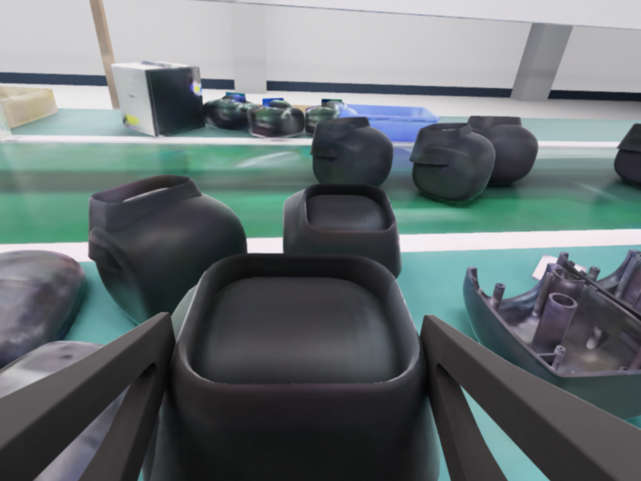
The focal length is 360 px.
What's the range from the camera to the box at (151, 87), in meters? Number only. 0.703
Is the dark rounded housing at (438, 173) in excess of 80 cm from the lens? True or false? False.
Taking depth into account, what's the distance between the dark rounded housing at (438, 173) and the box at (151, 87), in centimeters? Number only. 58.6
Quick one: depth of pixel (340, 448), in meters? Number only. 0.100
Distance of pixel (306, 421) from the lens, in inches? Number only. 3.8
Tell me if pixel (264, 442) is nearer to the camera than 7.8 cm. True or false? False.
